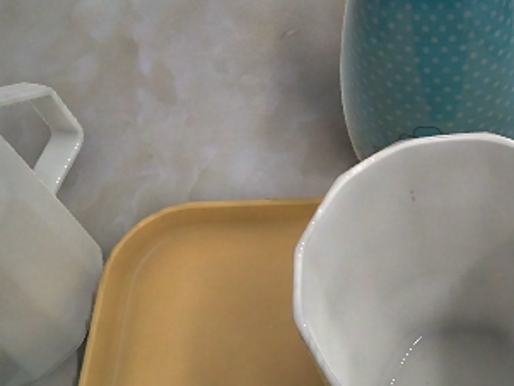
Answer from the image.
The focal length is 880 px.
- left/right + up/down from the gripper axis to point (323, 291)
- The alignment correction needed for point (323, 291) in the gripper's frame is 0.002 m to the left and 0.049 m down.
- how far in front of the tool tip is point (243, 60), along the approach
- The forward offset of point (243, 60) from the gripper's fingertips along the approach axis is 0.331 m.
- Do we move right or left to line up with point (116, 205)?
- Point (116, 205) is positioned to the gripper's left.
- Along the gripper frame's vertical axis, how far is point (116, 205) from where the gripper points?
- The up/down move of the end effector in its own frame that lines it up with point (116, 205) is 0.059 m down.
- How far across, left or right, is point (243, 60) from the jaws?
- Seen from the wrist camera, point (243, 60) is offset from the fingertips by 0.049 m to the left.
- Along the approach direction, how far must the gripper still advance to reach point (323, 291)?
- Only counting the approach direction, point (323, 291) is forward of the fingertip plane by 0.145 m.
